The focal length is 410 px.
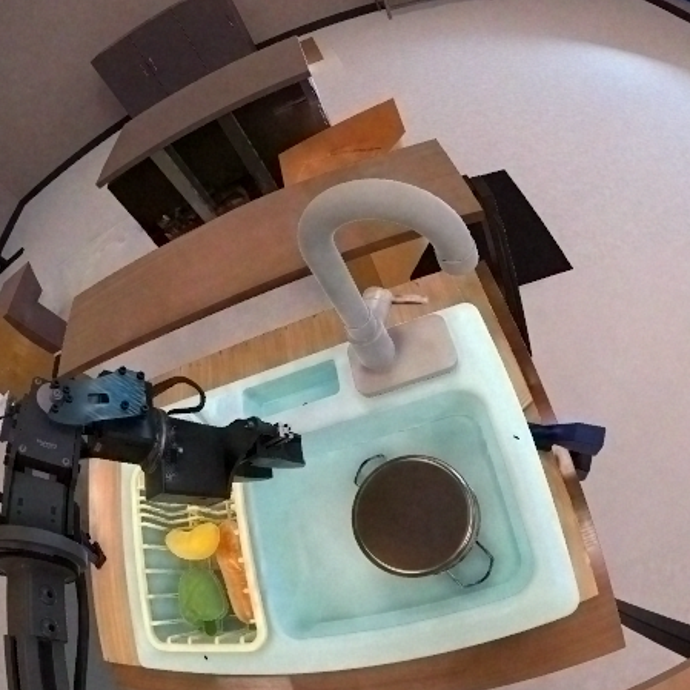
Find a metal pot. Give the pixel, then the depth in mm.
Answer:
[424, 504], 263 mm

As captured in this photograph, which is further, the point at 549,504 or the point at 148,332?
the point at 148,332

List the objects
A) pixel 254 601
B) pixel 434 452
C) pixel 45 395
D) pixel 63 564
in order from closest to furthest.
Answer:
pixel 63 564
pixel 45 395
pixel 254 601
pixel 434 452

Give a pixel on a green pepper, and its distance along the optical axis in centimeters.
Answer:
[192,587], 29.5 centimeters

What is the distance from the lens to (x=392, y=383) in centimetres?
31.5

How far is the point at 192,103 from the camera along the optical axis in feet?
3.764

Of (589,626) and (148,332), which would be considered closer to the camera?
(589,626)

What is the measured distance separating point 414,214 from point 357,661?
0.291 metres

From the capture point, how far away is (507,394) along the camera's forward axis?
0.290 m

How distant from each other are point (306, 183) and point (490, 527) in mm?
440

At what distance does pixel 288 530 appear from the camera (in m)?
0.334

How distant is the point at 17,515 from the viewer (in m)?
0.120

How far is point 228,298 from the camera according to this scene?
0.439 meters

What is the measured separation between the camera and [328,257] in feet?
0.713

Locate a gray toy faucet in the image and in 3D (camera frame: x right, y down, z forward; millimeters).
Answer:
(460, 246), at (54, -47, 182)

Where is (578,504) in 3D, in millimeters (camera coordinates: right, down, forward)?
(214, 146, 310)

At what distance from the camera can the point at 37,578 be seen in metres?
0.108

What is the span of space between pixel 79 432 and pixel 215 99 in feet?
4.163

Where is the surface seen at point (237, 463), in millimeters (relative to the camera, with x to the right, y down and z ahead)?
(-64, 69, 227)

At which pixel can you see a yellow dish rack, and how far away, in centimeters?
[248,560], 28.4 centimeters

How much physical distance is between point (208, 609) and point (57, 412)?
229mm
